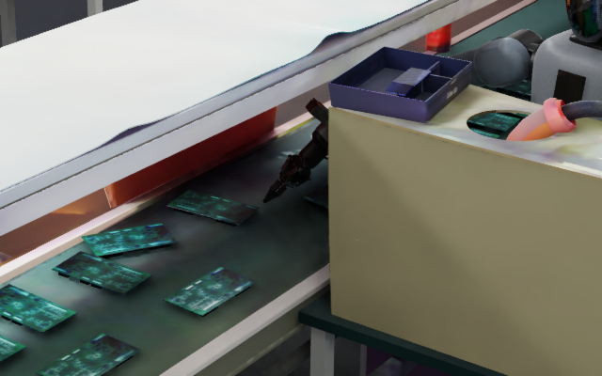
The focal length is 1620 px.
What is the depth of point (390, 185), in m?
3.086
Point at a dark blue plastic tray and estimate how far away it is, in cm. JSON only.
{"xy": [424, 82], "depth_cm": 318.3}
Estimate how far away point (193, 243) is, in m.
3.522
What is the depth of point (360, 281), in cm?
321.7
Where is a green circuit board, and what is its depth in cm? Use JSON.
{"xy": [81, 262], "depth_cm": 339.4}
